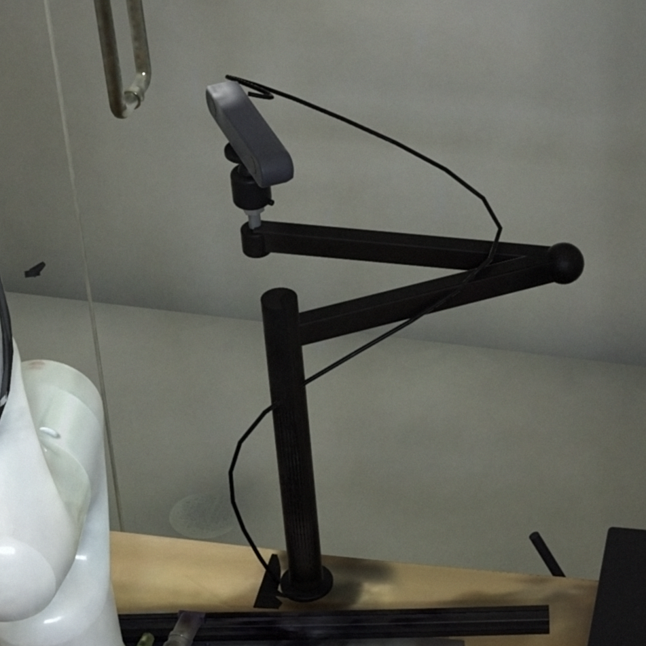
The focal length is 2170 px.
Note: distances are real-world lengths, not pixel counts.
1. What is the Euclidean distance between the spot at pixel (545,281) and the spot at pixel (257,210)?
28 centimeters
2. Check whether the distance from the camera to the spot at pixel (319,240) exceeds 90 centimeters.
yes
3. how about the spot at pixel (257,210), is it farther than 85 centimeters from the camera
yes
4. Tell me which of the spot at pixel (113,110) and the spot at pixel (545,281) sits nearer to the lens.
the spot at pixel (545,281)
5. Is the spot at pixel (341,241) less than 90 centimeters away from where the picture was taken?
no
6. The spot at pixel (341,241) to the spot at pixel (297,641), how far?
39 centimeters
7. How far does the camera sit from the spot at pixel (130,566)?
223 centimeters
